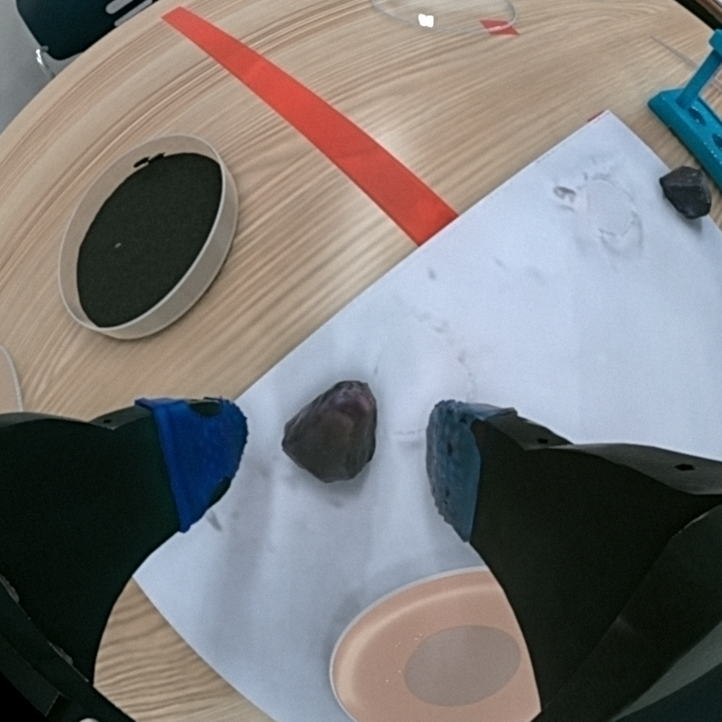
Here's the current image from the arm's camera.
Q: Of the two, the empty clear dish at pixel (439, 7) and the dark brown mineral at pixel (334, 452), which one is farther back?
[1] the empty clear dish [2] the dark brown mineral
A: 1
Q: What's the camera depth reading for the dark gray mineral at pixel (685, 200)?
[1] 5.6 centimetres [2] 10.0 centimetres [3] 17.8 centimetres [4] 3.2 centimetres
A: 2
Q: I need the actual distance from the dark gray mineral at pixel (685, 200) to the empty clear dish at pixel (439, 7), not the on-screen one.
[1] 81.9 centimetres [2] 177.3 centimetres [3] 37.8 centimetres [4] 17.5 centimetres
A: 4
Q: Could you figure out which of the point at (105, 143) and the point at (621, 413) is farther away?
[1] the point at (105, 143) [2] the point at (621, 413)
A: 1
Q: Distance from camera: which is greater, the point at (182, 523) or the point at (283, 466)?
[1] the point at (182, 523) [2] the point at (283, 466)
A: 2
